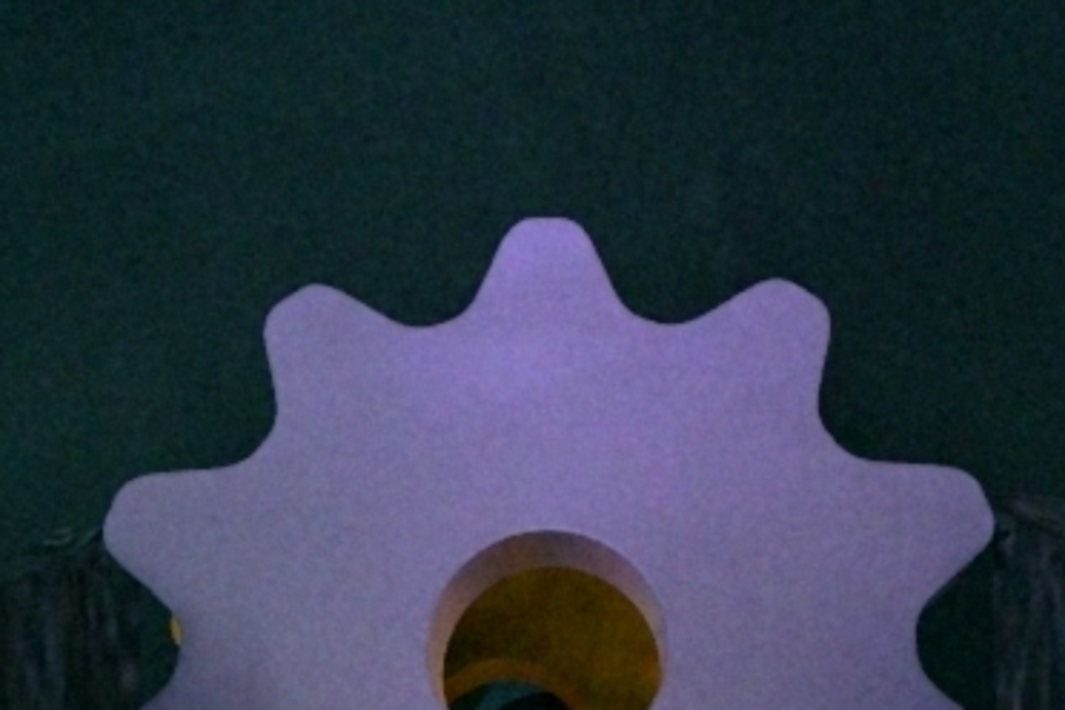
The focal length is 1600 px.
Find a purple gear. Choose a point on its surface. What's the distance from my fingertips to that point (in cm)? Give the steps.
Where the fingertips would meet: at (560, 568), depth ≈ 9.7 cm
Purple gear: at (525, 448), depth ≈ 9.5 cm
Ahead = object depth - fingertip depth = 9.5 - 9.7 = -0.2 cm
Right of the fingertips ≈ -0.2 cm
Down from the fingertips ≈ -0.7 cm
Total distance = sqrt(ahead^2 + right^2 + down^2) = sqrt((-0.2)^2 + (-0.2)^2 + (-0.7)^2) = 0.8 cm
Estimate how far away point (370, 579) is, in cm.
9.2
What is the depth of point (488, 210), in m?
0.153
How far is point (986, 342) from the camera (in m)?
0.148
